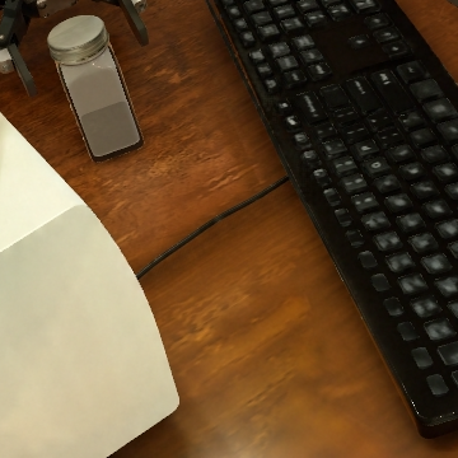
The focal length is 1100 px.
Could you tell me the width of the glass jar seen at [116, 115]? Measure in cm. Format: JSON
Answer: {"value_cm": 4.2}
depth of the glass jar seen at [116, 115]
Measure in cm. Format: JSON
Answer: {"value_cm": 81.7}
